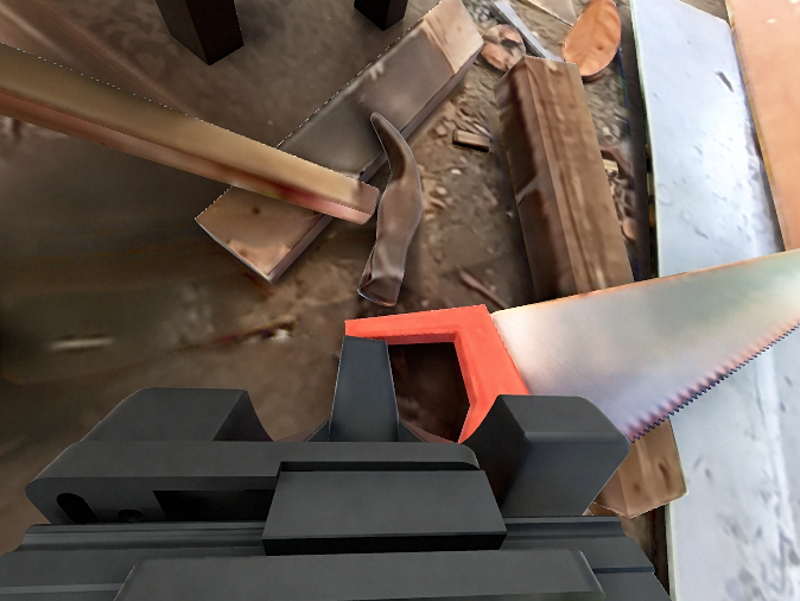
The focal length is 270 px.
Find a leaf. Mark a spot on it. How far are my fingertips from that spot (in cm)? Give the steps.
Where the fingertips would meet: at (361, 427), depth: about 15.4 cm
Leaf: at (594, 35), depth: about 35.8 cm
Ahead = object depth - fingertip depth = 35.8 - 15.4 = 20.4 cm
Right of the fingertips: about 28.8 cm
Down from the fingertips: about -42.4 cm
Distance = sqrt(ahead^2 + right^2 + down^2) = sqrt(20.4^2 + 28.8^2 + (-42.4)^2) = 55.2 cm
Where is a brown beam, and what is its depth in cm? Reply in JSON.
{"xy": [590, 257], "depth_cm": 20.8}
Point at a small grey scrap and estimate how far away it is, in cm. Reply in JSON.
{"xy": [522, 29], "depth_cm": 35.2}
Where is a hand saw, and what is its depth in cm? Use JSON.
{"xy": [716, 324], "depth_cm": 18.2}
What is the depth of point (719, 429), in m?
0.232
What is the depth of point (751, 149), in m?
0.323
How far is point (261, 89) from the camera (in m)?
0.232
